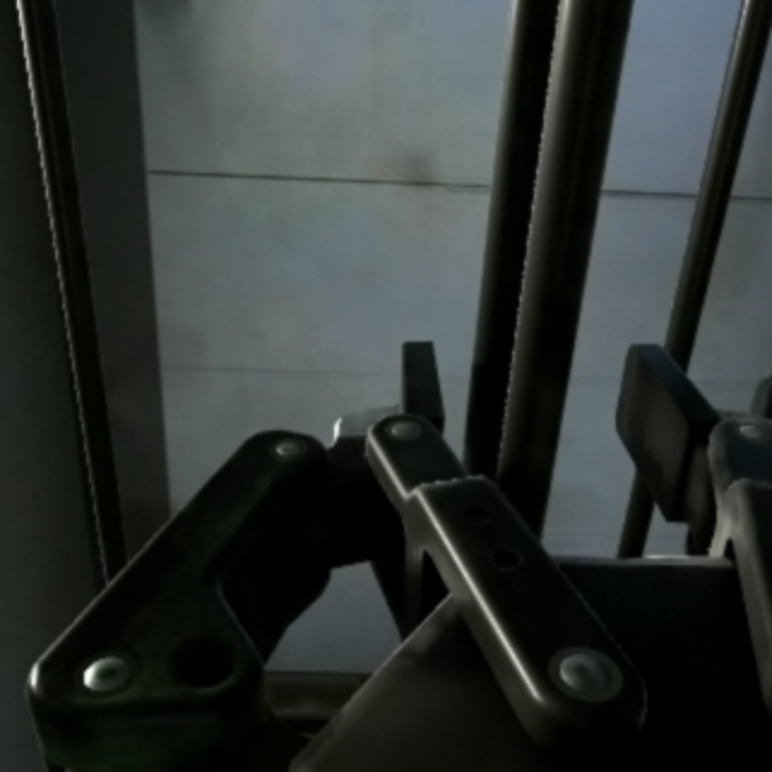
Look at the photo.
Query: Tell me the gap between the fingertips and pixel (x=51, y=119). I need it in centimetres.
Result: Estimated at 15.5 centimetres.
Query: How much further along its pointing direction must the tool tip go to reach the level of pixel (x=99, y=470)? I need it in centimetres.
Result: Approx. 7.6 centimetres.
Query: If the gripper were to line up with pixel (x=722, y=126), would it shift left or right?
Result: Right, I think.
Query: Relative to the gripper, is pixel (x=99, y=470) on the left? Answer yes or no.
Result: yes
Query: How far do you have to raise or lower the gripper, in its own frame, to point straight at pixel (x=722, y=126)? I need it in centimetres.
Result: Shift 4.4 centimetres up.
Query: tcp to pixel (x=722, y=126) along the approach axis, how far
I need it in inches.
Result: 3.1 inches in the pointing direction.
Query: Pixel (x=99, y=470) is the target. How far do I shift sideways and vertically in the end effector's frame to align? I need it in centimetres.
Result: Go 13.2 centimetres left and 7.2 centimetres down.
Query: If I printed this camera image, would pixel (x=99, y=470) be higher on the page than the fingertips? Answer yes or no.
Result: No.
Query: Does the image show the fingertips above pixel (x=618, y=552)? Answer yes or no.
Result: Yes.
